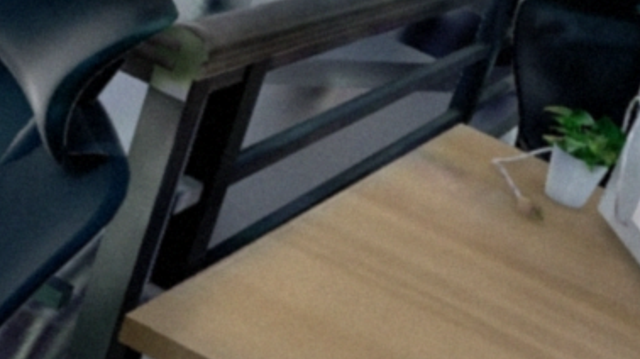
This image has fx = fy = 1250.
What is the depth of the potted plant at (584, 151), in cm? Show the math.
True size ≈ 16.7 cm
Edges: (584, 112), (584, 203)
Apparent size = 203 - 112 = 91 px
Depth = focal length * true size / apparent size = 1250 * 16.7 / 91 = 229.4 cm
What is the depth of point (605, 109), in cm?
325.6
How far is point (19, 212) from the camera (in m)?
1.319
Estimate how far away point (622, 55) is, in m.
3.270
